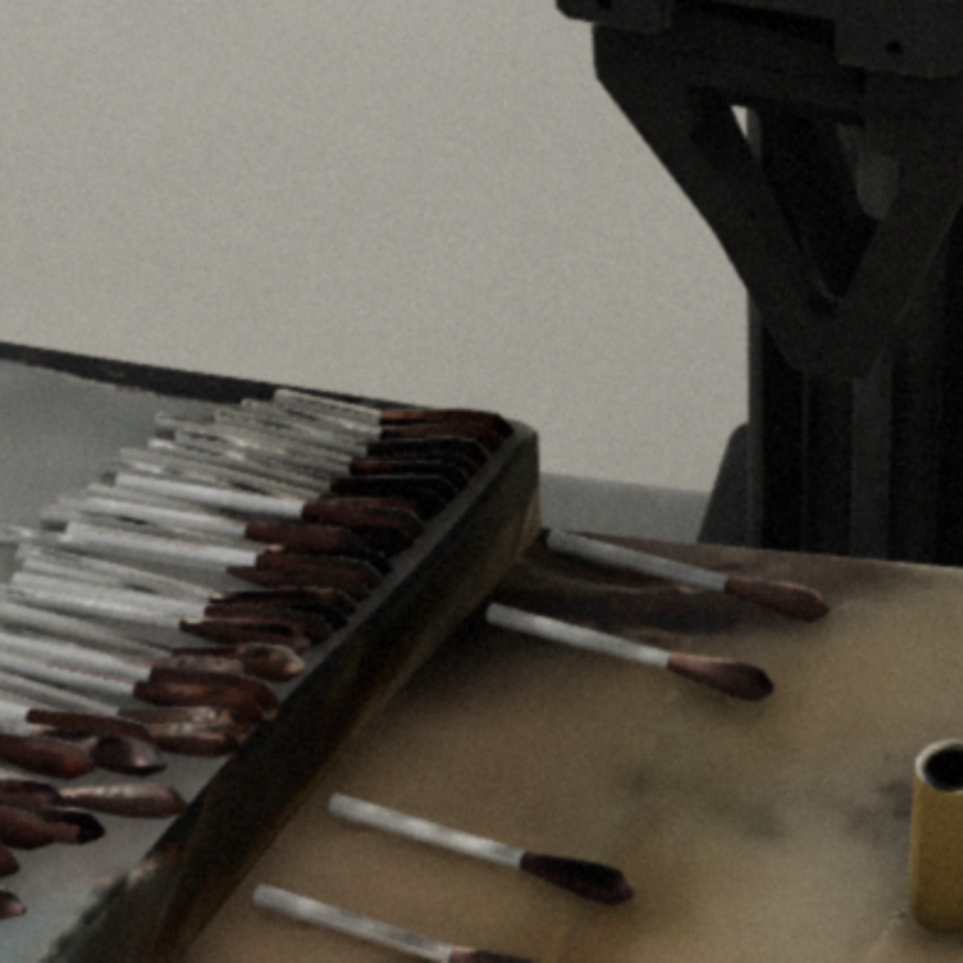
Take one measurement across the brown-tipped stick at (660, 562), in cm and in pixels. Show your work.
Physical span ≈ 5.6 cm
Opposite edges: (551, 531), (827, 611)
Apparent span = √((827 − 551)² + (611 − 531)²) = 287 px
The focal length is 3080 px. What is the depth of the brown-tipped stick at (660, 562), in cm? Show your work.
Depth = focal length × physical span / apparent span = 3080 × 5.6 / 287 = 60.1 cm
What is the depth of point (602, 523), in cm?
141.6
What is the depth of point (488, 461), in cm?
57.3
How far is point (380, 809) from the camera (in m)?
0.527
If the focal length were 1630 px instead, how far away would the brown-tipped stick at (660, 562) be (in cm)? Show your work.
Depth = focal length × physical span / apparent span = 1630 × 5.6 / 287 = 31.8 cm
